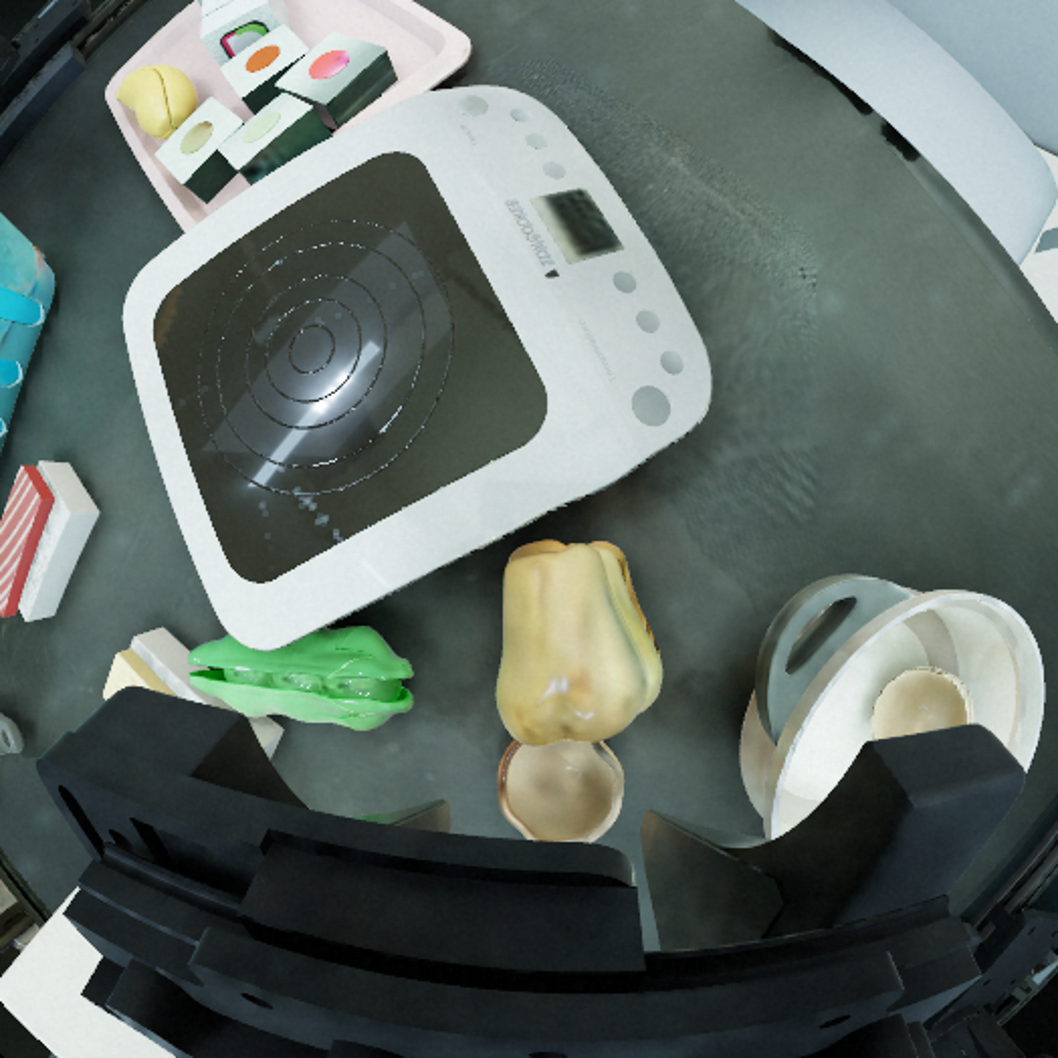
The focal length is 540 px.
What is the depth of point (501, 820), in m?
0.182
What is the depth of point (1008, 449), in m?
0.179
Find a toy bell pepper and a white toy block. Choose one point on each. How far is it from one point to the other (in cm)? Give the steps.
Toy bell pepper: pixel (570, 689), depth: about 13.3 cm
White toy block: pixel (229, 33), depth: about 14.7 cm
Offset in the image plane: about 31.1 cm
Depth offset = 14.7 - 13.3 = 1.4 cm
Straight-line distance = sqrt(offset in the image plane^2 + depth offset^2) = sqrt(31.1^2 + 1.4^2) = 31.1 cm
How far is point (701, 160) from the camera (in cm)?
17.9
